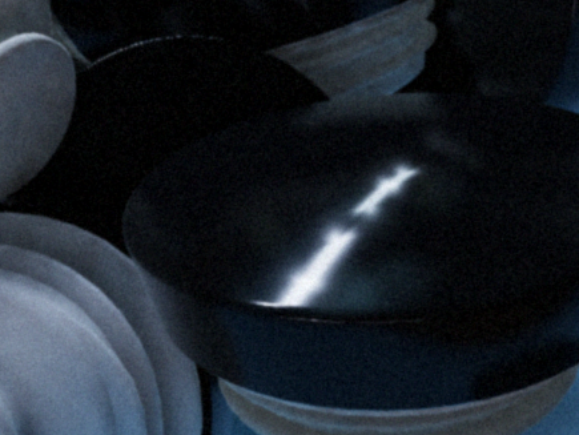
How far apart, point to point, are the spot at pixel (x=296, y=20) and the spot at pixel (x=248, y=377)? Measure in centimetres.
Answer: 9.0 cm
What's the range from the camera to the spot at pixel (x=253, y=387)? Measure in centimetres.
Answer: 10.0 cm
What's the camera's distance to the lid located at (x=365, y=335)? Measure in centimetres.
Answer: 8.8 cm
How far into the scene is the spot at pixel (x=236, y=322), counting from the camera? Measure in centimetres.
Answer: 9.4 cm
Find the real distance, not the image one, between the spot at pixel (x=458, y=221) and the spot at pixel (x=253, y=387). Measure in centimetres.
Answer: 3.3 cm
